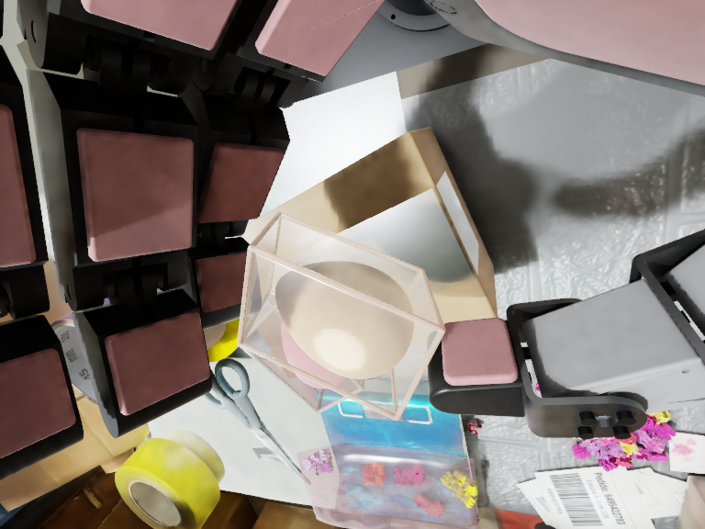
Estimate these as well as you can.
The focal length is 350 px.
- Any idea how far pixel 455,343 is from the clear case located at 293,312?
- About 55 mm apart.
- Which of these two is further from the camera: the yellow tape roll located at 170,474, pixel 48,5?
- The yellow tape roll located at 170,474 is deeper.
- Tell me the distance between pixel 545,446 and the yellow tape roll located at 170,474.
- Roughly 402 mm in a straight line.
- how far away is the clear case located at 293,312 from the camera in this shot
- 120 mm from the camera.
- When you look at this photo, can you tell me which of the two, pixel 562,79 or pixel 545,446, is positioned farther away from the camera that took it?
- It's pixel 545,446.
- which is deeper pixel 455,343 or pixel 147,230
- Pixel 455,343 is farther.
- For my depth test, please say which of pixel 334,418 and pixel 548,149 is the farther object.
- Pixel 334,418 sits farther back.
